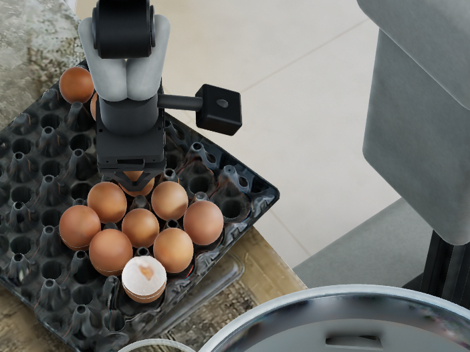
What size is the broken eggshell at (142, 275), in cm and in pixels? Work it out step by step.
True span ≈ 4.6 cm
Edge pixels: (125, 264), (162, 288)
Span in the image = √((162 − 125)² + (288 − 264)²) = 44 px
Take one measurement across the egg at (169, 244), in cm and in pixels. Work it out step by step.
True span ≈ 4.5 cm
Edge pixels: (159, 232), (187, 266)
Span in the image = √((187 − 159)² + (266 − 232)²) = 44 px
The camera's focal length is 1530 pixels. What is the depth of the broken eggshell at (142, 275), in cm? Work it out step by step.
Distance = focal length × true span / span in the image = 1530 × 4.6 / 44 = 160.0 cm
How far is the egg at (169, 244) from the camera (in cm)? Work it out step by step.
Distance = focal length × true span / span in the image = 1530 × 4.5 / 44 = 156.5 cm
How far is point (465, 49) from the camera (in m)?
1.38
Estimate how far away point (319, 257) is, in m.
2.28
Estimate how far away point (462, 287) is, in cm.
200.1
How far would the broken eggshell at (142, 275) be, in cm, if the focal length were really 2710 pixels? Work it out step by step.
Distance = focal length × true span / span in the image = 2710 × 4.6 / 44 = 283.3 cm
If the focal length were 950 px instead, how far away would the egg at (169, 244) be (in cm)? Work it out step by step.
Distance = focal length × true span / span in the image = 950 × 4.5 / 44 = 97.2 cm
